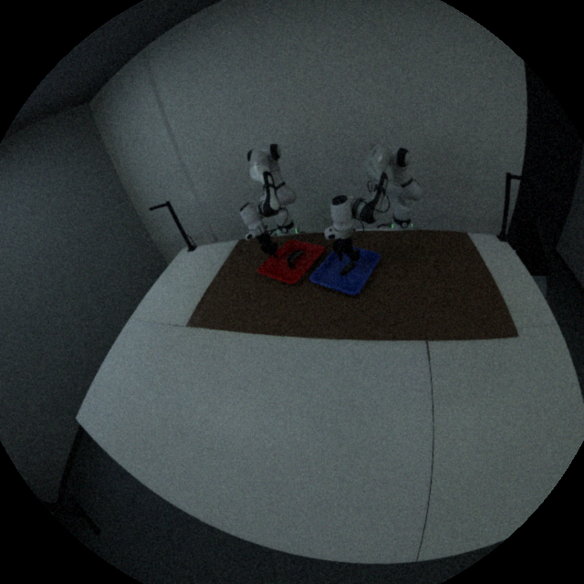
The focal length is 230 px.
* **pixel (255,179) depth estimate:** 1140 mm
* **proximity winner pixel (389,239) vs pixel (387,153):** pixel (387,153)
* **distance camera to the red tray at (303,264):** 1223 mm
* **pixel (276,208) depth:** 1123 mm
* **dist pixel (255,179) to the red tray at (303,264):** 550 mm
